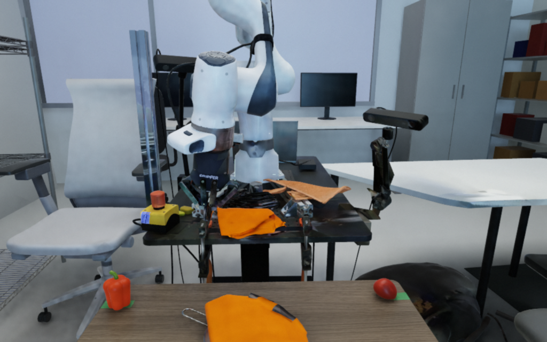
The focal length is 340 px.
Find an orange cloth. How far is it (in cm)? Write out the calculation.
Pixel: (229, 226)
Edge pixels: (218, 222), (284, 224)
Size in the image = √((284 - 218)² + (224 - 222)²) = 66 px
Physical size ≈ 17.4 cm
Distance = focal length · physical size / size in the image = 340 · 17.4 / 66 = 89.6 cm
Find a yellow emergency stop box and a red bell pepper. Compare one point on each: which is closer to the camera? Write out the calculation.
Yellow emergency stop box: pixel (167, 215), depth ≈ 91.1 cm
Red bell pepper: pixel (122, 290), depth ≈ 66.8 cm
Compare the depths: 66.8 < 91.1
Closer: red bell pepper
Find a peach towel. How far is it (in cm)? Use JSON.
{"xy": [306, 191], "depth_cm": 102.8}
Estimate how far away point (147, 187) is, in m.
0.984
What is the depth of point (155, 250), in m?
2.372
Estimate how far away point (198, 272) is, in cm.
210.3
